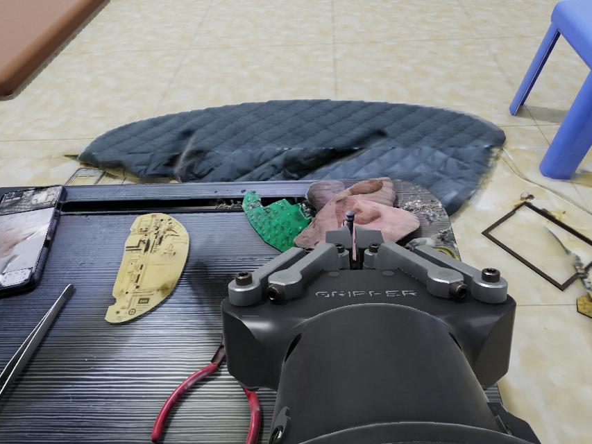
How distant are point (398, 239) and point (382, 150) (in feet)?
1.640

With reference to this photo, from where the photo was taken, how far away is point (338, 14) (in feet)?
4.787

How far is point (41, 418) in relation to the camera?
0.316m

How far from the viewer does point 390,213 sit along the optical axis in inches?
15.21

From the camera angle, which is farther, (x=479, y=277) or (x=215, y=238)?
(x=215, y=238)

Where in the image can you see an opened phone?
(4, 261)

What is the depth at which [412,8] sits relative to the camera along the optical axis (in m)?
1.453

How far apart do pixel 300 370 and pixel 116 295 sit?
349 mm

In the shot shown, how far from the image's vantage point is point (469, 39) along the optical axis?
125.1cm

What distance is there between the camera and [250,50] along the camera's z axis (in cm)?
130.6

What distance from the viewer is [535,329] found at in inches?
23.09

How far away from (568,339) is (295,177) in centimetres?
57.0

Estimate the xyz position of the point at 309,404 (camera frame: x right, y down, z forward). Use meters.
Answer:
(0.003, 0.032, 0.068)

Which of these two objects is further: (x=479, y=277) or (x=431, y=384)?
(x=479, y=277)

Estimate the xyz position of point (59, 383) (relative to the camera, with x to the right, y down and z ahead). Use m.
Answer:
(-0.196, 0.135, 0.333)

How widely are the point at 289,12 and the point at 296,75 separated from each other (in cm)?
50.0

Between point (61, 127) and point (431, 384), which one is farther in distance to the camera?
point (61, 127)

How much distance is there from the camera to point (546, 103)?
0.983 m
